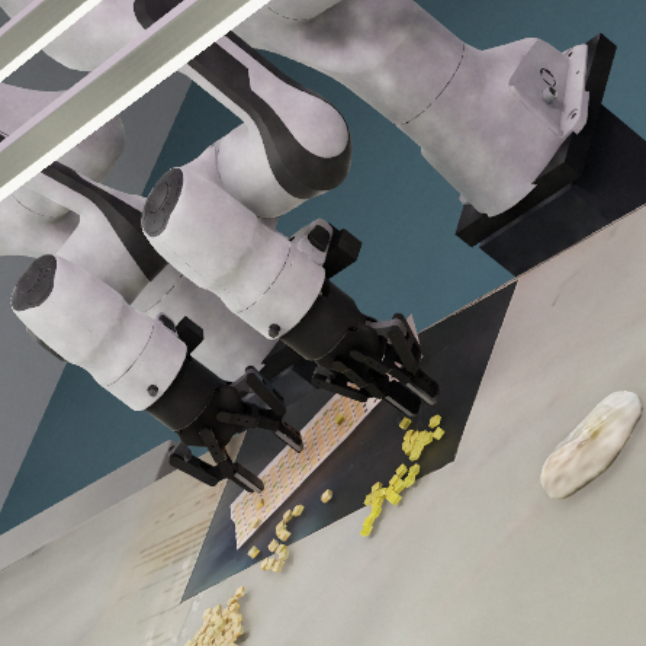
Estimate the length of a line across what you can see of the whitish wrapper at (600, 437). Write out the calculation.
True size ≈ 11.8 cm
Opposite edges: (547, 492), (641, 397)
Size in pixels = √((641 - 547)² + (492 - 397)²) = 134 px
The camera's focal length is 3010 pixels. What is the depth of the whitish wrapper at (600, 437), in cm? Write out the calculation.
Depth = focal length · true size / size in pixels = 3010 · 11.8 / 134 = 265.1 cm
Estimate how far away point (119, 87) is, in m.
2.06
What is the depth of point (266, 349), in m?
3.43
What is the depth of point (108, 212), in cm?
314.6
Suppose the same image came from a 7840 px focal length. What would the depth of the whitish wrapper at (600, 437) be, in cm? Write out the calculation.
Depth = focal length · true size / size in pixels = 7840 · 11.8 / 134 = 690.4 cm
